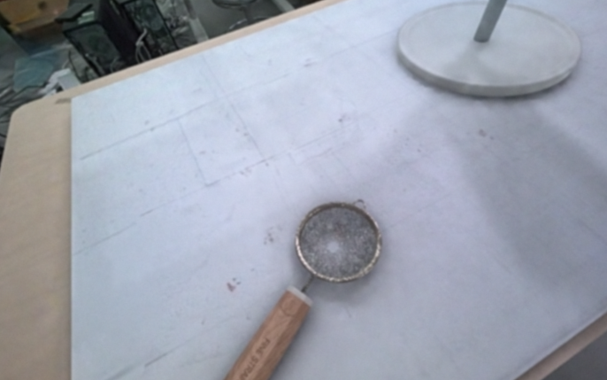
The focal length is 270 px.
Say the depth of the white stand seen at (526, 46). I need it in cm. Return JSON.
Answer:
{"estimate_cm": 33.6}
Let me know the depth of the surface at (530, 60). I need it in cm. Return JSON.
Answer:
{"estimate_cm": 32.0}
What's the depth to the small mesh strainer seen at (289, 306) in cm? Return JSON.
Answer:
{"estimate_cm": 18.5}
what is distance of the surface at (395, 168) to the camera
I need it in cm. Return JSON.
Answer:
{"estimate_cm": 26.6}
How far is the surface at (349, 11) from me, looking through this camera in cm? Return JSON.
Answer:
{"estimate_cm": 45.1}
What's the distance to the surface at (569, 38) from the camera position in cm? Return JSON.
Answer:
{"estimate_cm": 33.4}
